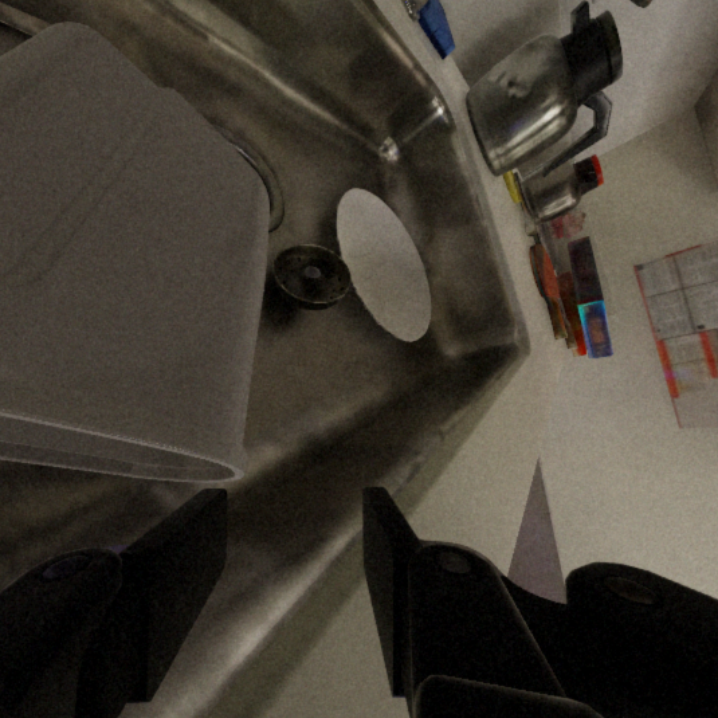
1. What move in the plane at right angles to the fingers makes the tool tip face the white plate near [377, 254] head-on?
right by 8.3 centimetres; up by 25.2 centimetres
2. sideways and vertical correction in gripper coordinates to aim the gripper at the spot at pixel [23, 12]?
left by 18.7 centimetres; up by 27.8 centimetres
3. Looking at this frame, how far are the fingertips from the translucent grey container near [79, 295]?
approx. 10.2 centimetres
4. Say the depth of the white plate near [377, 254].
approx. 45.9 centimetres
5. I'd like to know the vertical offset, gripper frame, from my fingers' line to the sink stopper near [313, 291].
up by 14.2 centimetres
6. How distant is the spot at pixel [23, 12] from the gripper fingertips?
approx. 34.4 centimetres
